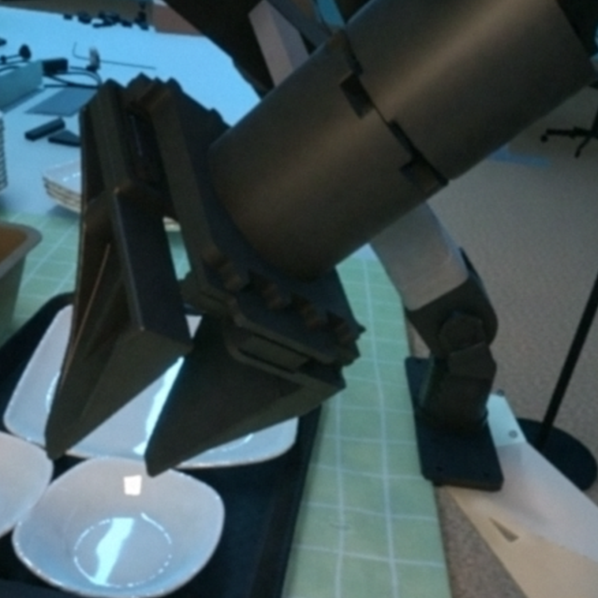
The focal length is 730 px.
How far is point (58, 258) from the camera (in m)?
0.897
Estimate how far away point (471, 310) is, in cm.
59.8
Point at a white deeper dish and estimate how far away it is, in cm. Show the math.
Location: (120, 554)
Opposite edges: (28, 507), (212, 554)
Span in the image = √((212 − 28)² + (554 − 507)²) = 190 px
Physical span ≈ 12.8 cm
Depth = focal length × physical span / span in the image = 730 × 12.8 / 190 = 49.2 cm
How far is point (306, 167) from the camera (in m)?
0.211
